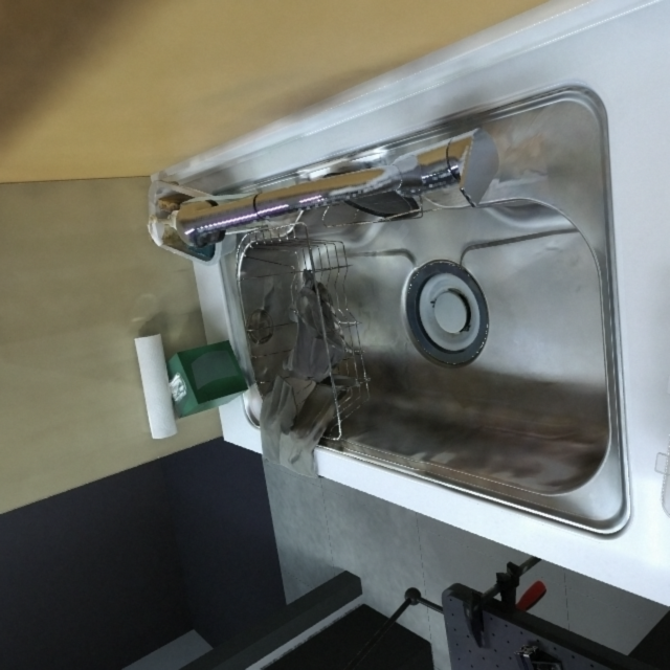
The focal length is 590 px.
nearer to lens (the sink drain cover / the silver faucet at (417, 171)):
The silver faucet.
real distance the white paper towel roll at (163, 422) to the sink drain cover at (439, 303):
24.4 in.
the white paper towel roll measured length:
8.6 in.
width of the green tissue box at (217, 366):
5.2 in.
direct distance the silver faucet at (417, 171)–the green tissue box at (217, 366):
28.1 in.
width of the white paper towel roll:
2.1 in.
